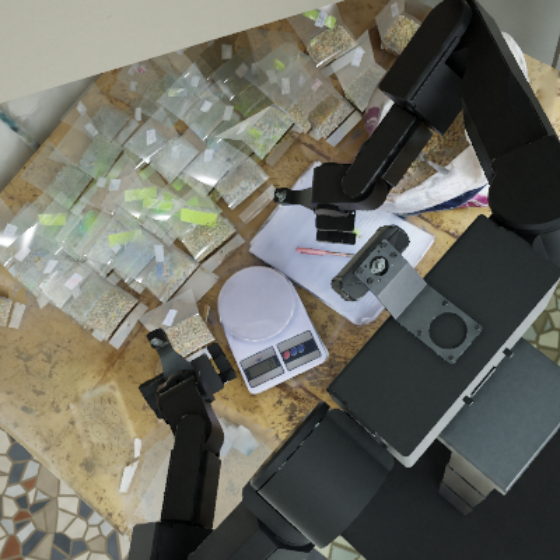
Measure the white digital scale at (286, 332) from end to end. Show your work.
Actual size ≈ 23.1 cm
Edges: (240, 270), (291, 377)
Size in pixels = √((291 − 240)² + (377 − 270)²) = 119 px
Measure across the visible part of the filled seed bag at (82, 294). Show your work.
Actual size ≈ 14.0 cm
Edges: (61, 277), (118, 322)
Size in pixels = √((118 − 61)² + (322 − 277)²) = 73 px
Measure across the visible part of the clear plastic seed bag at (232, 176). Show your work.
Actual size ≈ 12.7 cm
Edges: (201, 153), (251, 191)
Size in pixels = √((251 − 201)² + (191 − 153)²) = 63 px
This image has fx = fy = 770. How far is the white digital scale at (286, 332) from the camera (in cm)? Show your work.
Depth = focal length × actual size / size in pixels = 770 × 23.1 / 119 = 149.5 cm
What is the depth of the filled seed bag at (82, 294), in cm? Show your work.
Depth = focal length × actual size / size in pixels = 770 × 14.0 / 73 = 147.7 cm
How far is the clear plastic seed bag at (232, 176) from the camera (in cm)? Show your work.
Depth = focal length × actual size / size in pixels = 770 × 12.7 / 63 = 155.2 cm
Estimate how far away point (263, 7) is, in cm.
74.3
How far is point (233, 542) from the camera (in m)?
0.88
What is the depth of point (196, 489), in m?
1.05
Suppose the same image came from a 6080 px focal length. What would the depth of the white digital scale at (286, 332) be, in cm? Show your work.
Depth = focal length × actual size / size in pixels = 6080 × 23.1 / 119 = 1180.2 cm
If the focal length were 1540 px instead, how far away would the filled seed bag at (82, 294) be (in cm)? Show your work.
Depth = focal length × actual size / size in pixels = 1540 × 14.0 / 73 = 295.3 cm
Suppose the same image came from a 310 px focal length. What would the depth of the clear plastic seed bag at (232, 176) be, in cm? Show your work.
Depth = focal length × actual size / size in pixels = 310 × 12.7 / 63 = 62.5 cm
